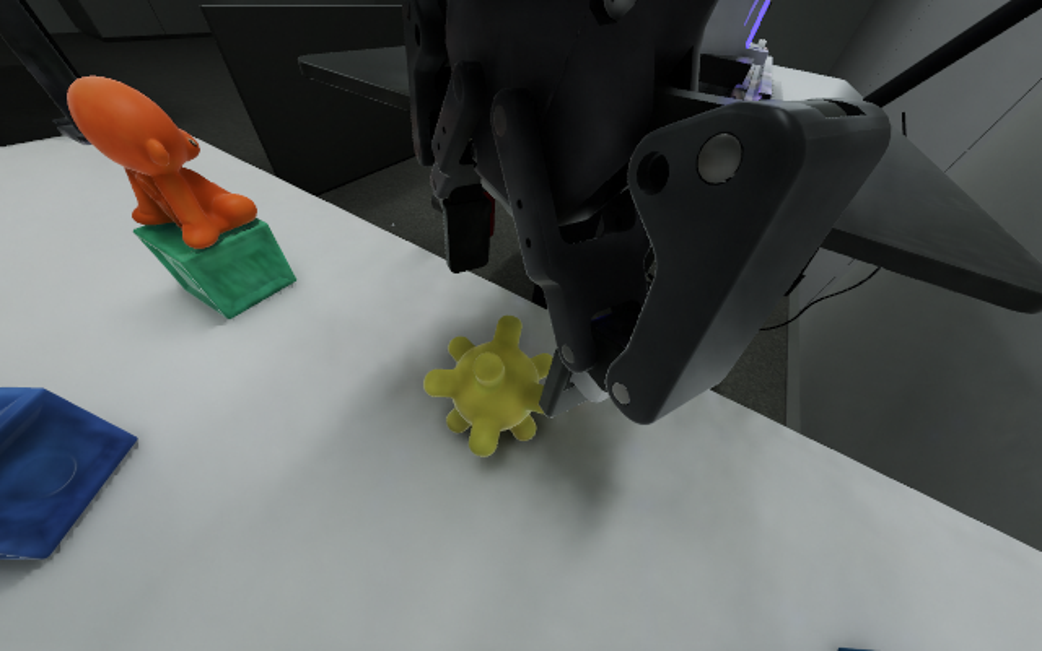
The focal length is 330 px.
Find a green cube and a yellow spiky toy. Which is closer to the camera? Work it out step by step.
Green cube: at (235, 257), depth ≈ 22.2 cm
Yellow spiky toy: at (485, 391), depth ≈ 16.2 cm
Compare the depths: 16.2 < 22.2
Closer: yellow spiky toy
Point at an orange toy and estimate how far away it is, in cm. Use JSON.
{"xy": [153, 145], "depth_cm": 16.7}
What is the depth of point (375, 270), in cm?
28.7
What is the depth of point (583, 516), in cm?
17.5
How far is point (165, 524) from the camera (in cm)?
15.4
